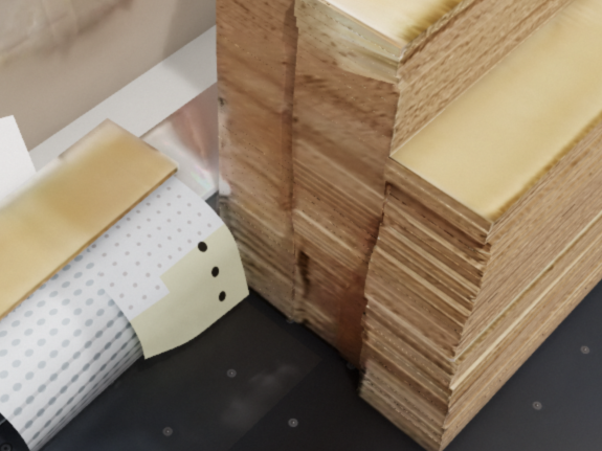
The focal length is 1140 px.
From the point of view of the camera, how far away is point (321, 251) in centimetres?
98.0

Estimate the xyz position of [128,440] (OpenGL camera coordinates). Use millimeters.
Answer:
(-152, -188, -1004)

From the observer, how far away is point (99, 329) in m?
0.964

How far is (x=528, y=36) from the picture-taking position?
36.17 inches

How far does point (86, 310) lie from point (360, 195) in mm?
259

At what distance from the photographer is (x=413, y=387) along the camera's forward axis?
0.968 m

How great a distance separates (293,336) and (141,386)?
0.151 m

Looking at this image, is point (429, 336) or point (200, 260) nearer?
point (429, 336)

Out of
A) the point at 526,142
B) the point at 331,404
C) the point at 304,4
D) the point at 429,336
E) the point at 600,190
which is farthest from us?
the point at 331,404

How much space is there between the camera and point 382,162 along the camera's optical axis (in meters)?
0.836

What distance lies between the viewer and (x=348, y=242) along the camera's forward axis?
93.6 cm

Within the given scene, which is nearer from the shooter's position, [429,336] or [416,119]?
[416,119]

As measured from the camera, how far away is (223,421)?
1.022 metres

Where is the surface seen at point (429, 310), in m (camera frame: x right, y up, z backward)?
(0.099, -0.065, -0.885)

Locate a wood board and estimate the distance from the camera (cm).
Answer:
(7, 254), 97.1 cm

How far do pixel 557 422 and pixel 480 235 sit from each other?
31.0 centimetres

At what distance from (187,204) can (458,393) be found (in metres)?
0.292

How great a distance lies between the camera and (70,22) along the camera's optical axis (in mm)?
1471
